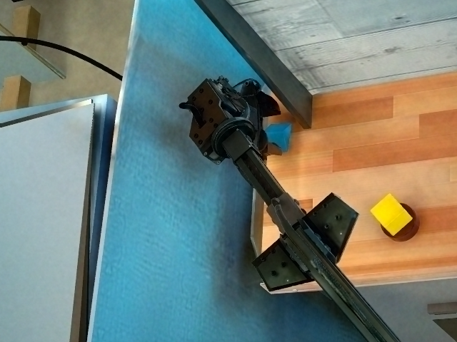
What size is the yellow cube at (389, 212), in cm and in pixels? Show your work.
Physical size ≈ 3.9 cm
Endpoints: (379, 201), (402, 227)
Apparent size = √((402 − 379)² + (227 − 201)²) = 35 px
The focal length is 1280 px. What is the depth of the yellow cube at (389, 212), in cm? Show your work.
Depth = focal length × physical size / apparent size = 1280 × 3.9 / 35 = 142.6 cm
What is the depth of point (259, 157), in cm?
133.2
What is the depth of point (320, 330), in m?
1.736
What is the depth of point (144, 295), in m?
1.453
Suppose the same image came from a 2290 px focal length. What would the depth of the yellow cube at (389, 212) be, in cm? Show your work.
Depth = focal length × physical size / apparent size = 2290 × 3.9 / 35 = 255.2 cm
